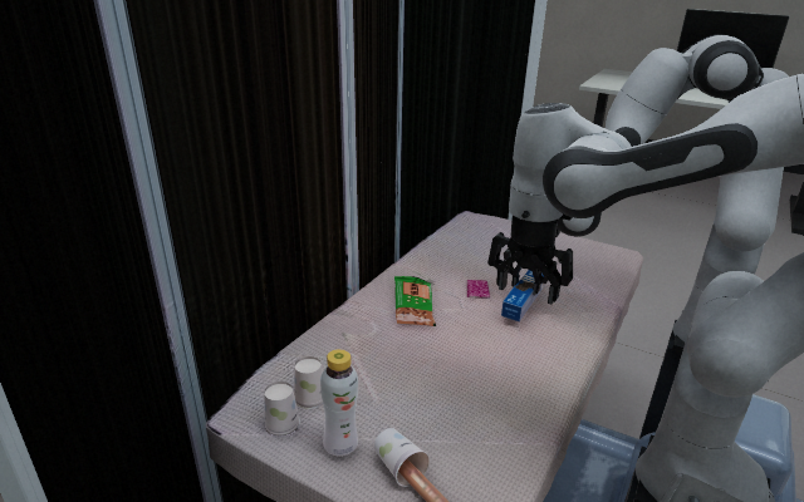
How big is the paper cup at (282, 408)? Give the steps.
Real size: about 10.4 cm
Opposite edges: (282, 381), (282, 436)
Size in pixels = 436 - 381 = 55 px
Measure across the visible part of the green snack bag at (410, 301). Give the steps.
Real size: about 9.4 cm
Opposite edges: (396, 301), (431, 301)
Size in pixels = 431 - 396 = 35 px
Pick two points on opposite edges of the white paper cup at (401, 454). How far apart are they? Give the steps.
Real size: about 6.0 cm
Opposite edges: (386, 465), (414, 445)
Size in pixels = sqrt((414 - 386)^2 + (465 - 445)^2) = 34 px
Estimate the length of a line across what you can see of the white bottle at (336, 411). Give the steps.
Real size: about 5.6 cm
Opposite edges: (324, 411), (355, 411)
Size in pixels = 355 - 324 = 31 px
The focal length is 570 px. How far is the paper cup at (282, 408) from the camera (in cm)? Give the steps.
Distance from the camera = focal length * real size / size in pixels = 570 * 10.4 / 55 = 107.8 cm
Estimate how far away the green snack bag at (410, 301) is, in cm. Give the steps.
Distance from the camera = focal length * real size / size in pixels = 570 * 9.4 / 35 = 153.1 cm
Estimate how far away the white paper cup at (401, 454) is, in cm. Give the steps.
Distance from the camera = focal length * real size / size in pixels = 570 * 6.0 / 34 = 100.6 cm
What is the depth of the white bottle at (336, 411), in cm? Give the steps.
Distance from the camera = focal length * real size / size in pixels = 570 * 5.6 / 31 = 103.0 cm
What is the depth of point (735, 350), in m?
0.758
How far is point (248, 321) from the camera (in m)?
1.391
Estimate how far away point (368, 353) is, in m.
1.340
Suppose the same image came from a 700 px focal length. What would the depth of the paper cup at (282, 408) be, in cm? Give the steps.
Distance from the camera = focal length * real size / size in pixels = 700 * 10.4 / 55 = 132.4 cm
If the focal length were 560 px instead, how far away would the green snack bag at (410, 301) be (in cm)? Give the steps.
Distance from the camera = focal length * real size / size in pixels = 560 * 9.4 / 35 = 150.4 cm
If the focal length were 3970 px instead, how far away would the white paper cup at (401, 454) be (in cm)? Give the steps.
Distance from the camera = focal length * real size / size in pixels = 3970 * 6.0 / 34 = 700.6 cm
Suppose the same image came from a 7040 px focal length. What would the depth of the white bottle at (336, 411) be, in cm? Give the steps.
Distance from the camera = focal length * real size / size in pixels = 7040 * 5.6 / 31 = 1271.7 cm
